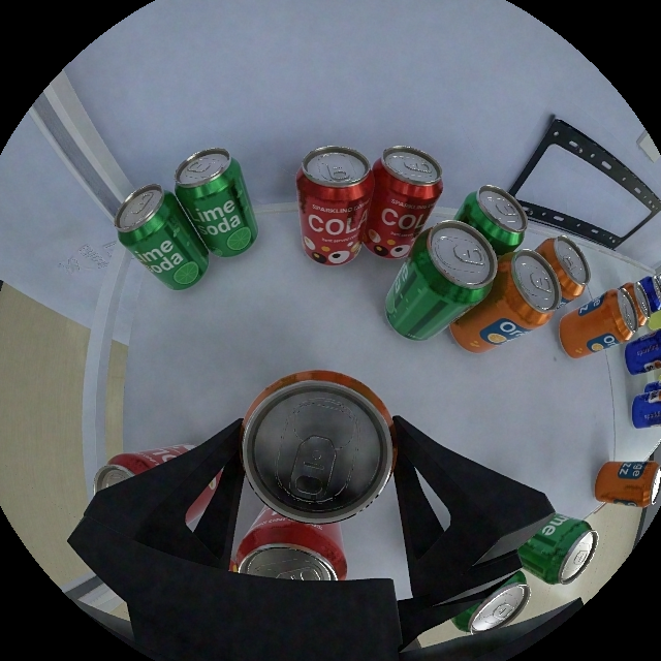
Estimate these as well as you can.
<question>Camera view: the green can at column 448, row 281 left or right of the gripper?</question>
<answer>right</answer>
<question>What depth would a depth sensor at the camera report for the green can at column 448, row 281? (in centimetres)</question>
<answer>14.8 cm</answer>
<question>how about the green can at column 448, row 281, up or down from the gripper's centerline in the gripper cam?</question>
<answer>up</answer>
